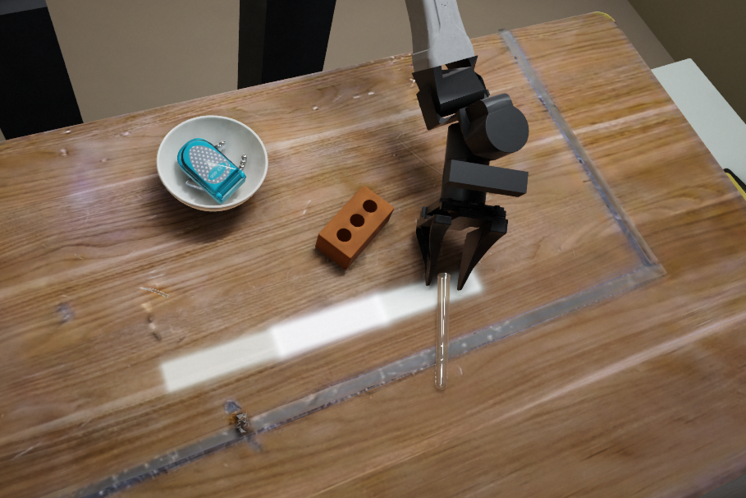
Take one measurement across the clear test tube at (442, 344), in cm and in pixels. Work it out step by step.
Real size ~ 15.3 cm
Edges: (441, 389), (444, 272)
Size in the image = sqrt((444 - 441)**2 + (389 - 272)**2) = 117 px
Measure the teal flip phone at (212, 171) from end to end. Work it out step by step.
Real size ~ 8.8 cm
Edges: (183, 145), (235, 191)
Size in the image = sqrt((235 - 183)**2 + (191 - 145)**2) = 69 px
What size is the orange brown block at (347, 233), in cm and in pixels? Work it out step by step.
Real size ~ 10.7 cm
Edges: (327, 257), (379, 197)
Size in the image = sqrt((379 - 327)**2 + (257 - 197)**2) = 79 px
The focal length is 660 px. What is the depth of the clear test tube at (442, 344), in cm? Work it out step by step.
Distance = focal length * real size / size in the image = 660 * 15.3 / 117 = 86.3 cm
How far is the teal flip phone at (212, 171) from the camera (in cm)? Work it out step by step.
Distance = focal length * real size / size in the image = 660 * 8.8 / 69 = 84.2 cm
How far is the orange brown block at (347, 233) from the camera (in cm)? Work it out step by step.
Distance = focal length * real size / size in the image = 660 * 10.7 / 79 = 89.4 cm
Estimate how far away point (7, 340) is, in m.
0.770
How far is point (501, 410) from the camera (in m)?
0.812
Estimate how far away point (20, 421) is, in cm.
73.2
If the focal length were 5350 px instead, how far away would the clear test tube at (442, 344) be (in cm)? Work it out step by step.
Distance = focal length * real size / size in the image = 5350 * 15.3 / 117 = 699.6 cm
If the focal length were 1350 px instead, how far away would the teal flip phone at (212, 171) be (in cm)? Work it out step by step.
Distance = focal length * real size / size in the image = 1350 * 8.8 / 69 = 172.2 cm
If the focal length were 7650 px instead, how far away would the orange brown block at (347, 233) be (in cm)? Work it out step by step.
Distance = focal length * real size / size in the image = 7650 * 10.7 / 79 = 1036.1 cm
